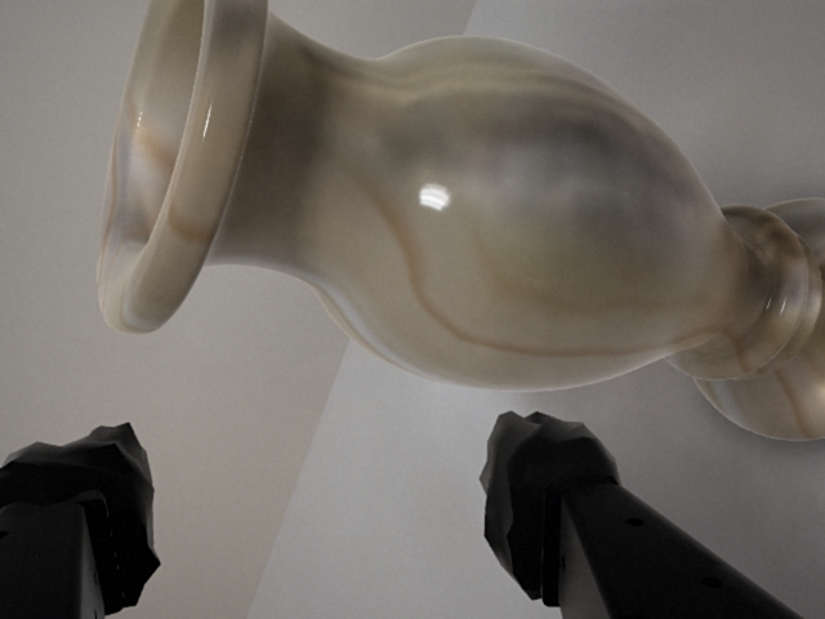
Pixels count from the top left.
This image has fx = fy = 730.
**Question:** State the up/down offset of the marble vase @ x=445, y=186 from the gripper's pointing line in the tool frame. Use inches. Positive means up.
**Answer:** +1.2

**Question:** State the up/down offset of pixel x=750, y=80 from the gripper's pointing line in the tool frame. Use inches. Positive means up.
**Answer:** +1.7

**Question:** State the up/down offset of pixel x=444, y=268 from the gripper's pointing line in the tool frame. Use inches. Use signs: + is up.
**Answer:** +0.6

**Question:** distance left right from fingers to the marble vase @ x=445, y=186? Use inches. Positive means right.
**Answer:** +0.5

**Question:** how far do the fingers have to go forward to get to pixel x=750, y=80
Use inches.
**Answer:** 7.3

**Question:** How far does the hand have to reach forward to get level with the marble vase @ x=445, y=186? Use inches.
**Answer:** 1.4

